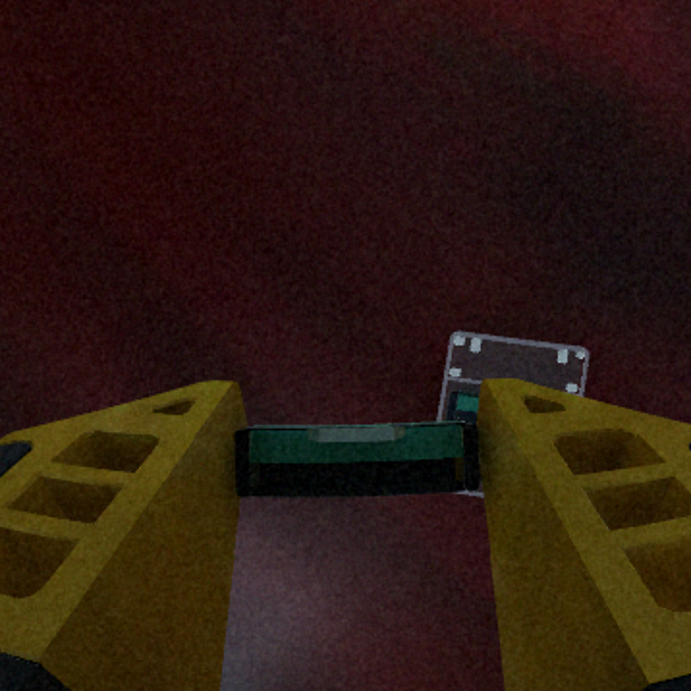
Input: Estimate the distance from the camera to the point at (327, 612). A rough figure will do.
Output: The depth is 21 centimeters.
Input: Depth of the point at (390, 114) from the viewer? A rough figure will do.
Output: It's 20 centimeters away.
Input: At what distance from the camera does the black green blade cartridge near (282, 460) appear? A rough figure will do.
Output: About 9 centimeters from the camera.
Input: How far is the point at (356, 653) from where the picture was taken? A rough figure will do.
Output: About 21 centimeters from the camera.
